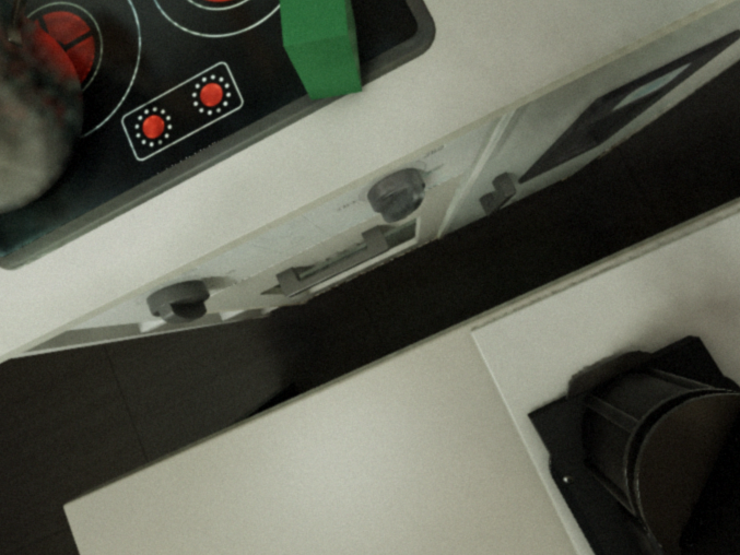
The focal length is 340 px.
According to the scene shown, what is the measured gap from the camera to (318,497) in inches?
11.50

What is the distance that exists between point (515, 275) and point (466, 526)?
0.516 metres

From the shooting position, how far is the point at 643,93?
0.906ft

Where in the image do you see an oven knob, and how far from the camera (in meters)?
[407, 185], 0.219 meters

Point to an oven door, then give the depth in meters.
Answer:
(332, 268), 0.346 meters

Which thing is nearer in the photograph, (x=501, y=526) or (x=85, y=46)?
(x=85, y=46)

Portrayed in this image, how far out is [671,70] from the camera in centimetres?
25.0

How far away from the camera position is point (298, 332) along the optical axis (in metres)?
0.745

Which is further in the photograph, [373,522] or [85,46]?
[373,522]

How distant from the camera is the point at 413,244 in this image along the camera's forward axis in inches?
23.79

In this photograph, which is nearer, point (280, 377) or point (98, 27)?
point (98, 27)

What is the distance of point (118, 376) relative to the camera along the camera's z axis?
2.599 ft

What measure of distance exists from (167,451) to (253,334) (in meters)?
0.329

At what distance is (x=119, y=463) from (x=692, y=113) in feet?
4.688

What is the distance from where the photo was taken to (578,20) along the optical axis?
164mm

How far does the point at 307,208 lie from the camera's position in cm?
18.3

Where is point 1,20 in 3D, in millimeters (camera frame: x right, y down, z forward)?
(-161, -113, 149)

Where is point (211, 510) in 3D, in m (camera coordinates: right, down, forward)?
(-0.140, 0.207, 0.303)

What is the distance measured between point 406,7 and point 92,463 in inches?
42.02
